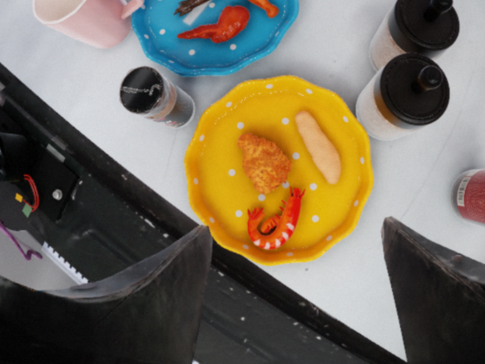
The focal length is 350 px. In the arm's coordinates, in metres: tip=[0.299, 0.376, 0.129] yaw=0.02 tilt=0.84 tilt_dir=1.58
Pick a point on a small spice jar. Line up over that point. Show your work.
Small spice jar: at (181, 113)
Going straight down, the gripper lands at: (293, 194)
Offset right in the picture: about -0.107 m
Offset up in the picture: about 0.086 m
Picture right, in the arm's axes = (cos(yaw), sin(yaw)) = (cos(0.02), sin(0.02)) = (1.000, 0.020)
Picture up, in the arm's axes = (-sin(yaw), cos(yaw)) = (-0.020, 1.000)
Move = offset right * picture right + offset up * picture up = -0.107 * (1.000, 0.020) + 0.086 * (-0.020, 1.000) = (-0.109, 0.084) m
Target = tip + move = (0.299, 0.376) + (-0.109, 0.084) = (0.190, 0.460) m
Distance to move = sqrt((-0.109)^2 + 0.084^2) = 0.138 m
Lined up before the move (within 0.02 m)? 0.138 >= 0.02, so no
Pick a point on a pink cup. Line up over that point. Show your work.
Pink cup: at (88, 17)
Going straight down, the gripper lands at: (293, 194)
Offset right in the picture: about -0.195 m
Offset up in the picture: about 0.189 m
Picture right, in the arm's axes = (cos(yaw), sin(yaw)) = (cos(0.02), sin(0.02)) = (1.000, 0.020)
Picture up, in the arm's axes = (-sin(yaw), cos(yaw)) = (-0.020, 1.000)
Move = offset right * picture right + offset up * picture up = -0.195 * (1.000, 0.020) + 0.189 * (-0.020, 1.000) = (-0.199, 0.185) m
Target = tip + move = (0.299, 0.376) + (-0.199, 0.185) = (0.100, 0.561) m
Distance to move = sqrt((-0.199)^2 + 0.185^2) = 0.272 m
Lined up before the move (within 0.02 m)? 0.272 >= 0.02, so no
